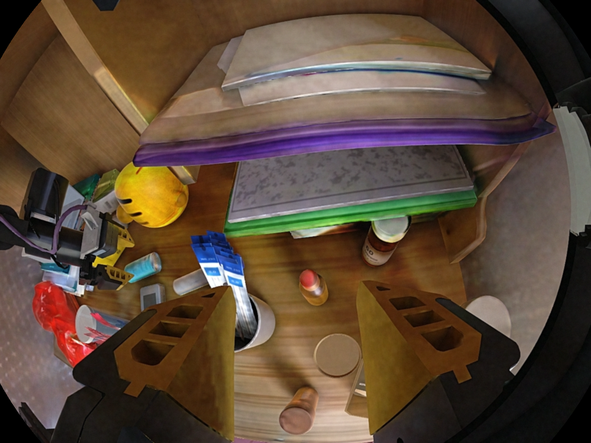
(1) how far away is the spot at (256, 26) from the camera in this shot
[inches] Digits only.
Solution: 9.2
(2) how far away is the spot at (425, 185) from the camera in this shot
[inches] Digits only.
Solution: 8.4
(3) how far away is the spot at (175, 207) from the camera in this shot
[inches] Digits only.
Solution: 14.5
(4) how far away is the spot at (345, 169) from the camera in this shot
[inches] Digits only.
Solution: 10.1
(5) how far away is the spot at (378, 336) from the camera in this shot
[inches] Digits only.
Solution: 2.6
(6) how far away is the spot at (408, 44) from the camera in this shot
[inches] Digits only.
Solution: 6.1
